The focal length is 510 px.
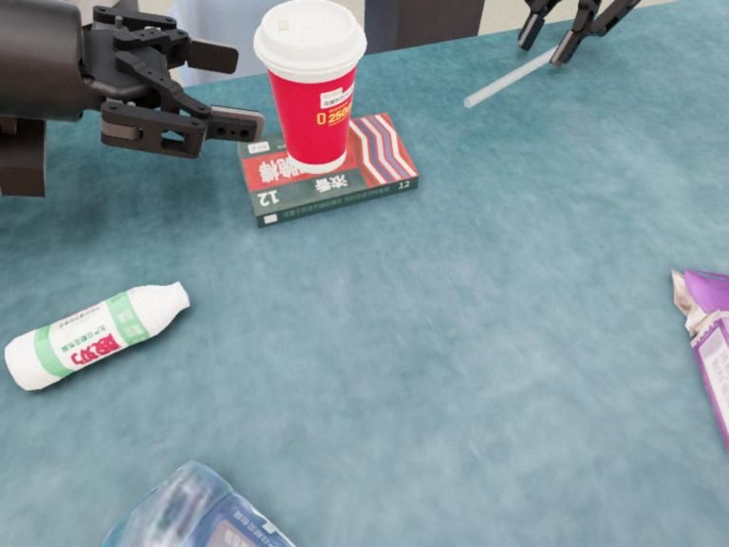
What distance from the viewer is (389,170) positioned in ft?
1.562

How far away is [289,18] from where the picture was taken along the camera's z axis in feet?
1.293

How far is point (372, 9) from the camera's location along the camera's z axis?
831 mm

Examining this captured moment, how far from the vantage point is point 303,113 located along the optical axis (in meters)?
0.410

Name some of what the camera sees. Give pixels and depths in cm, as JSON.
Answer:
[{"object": "straw", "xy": [505, 79], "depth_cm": 57.8}]

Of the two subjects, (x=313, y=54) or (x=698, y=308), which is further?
(x=698, y=308)

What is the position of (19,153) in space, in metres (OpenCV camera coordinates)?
(-0.230, -0.080, 0.343)

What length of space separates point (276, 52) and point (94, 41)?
0.400 ft

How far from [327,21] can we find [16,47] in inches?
8.17

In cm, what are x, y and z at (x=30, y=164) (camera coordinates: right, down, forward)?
(-22.1, -7.2, 34.0)

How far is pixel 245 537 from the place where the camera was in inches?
10.13

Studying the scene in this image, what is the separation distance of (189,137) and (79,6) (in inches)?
16.55

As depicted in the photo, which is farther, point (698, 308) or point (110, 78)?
point (698, 308)

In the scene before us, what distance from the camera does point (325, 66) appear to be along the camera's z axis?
1.212 ft

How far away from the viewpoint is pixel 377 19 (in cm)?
82.3

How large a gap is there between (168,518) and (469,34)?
0.787 m

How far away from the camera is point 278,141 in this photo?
1.629ft
